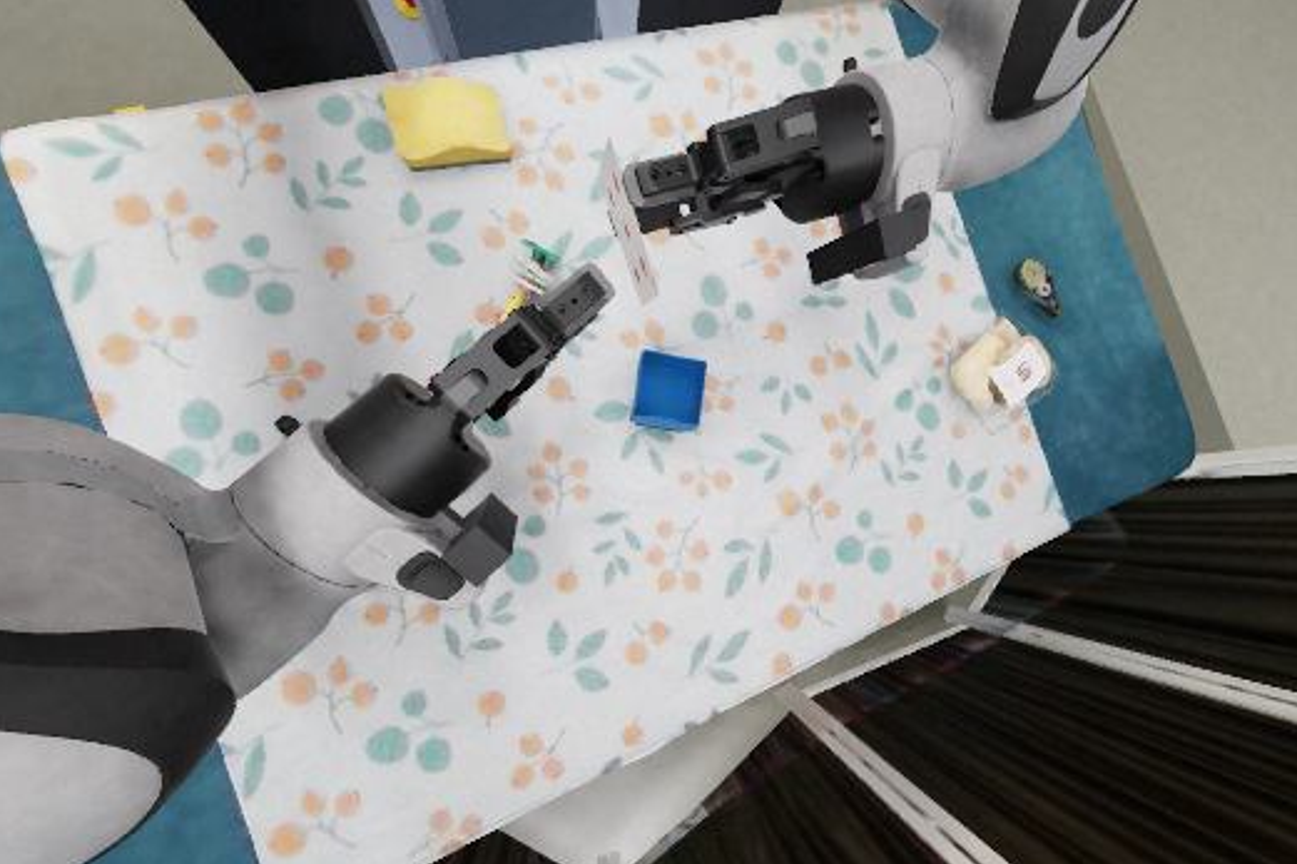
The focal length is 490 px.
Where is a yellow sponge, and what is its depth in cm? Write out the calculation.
Position in the image: (469, 118)
Opposite edges: (391, 128), (502, 117)
Size in pixels = sqrt((502 - 391)^2 + (128 - 117)^2) = 112 px
Actual size: about 9.7 cm
Depth = focal length * actual size / size in pixels = 490 * 9.7 / 112 = 42.4 cm
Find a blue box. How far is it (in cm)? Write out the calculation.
Position in the image: (680, 397)
Opposite edges: (663, 430), (674, 356)
Size in pixels = sqrt((674 - 663)^2 + (430 - 356)^2) = 75 px
Actual size: about 7.1 cm
Depth = focal length * actual size / size in pixels = 490 * 7.1 / 75 = 46.4 cm
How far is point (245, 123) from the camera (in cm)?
43.9
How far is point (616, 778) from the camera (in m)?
1.16
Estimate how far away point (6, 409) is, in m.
0.39
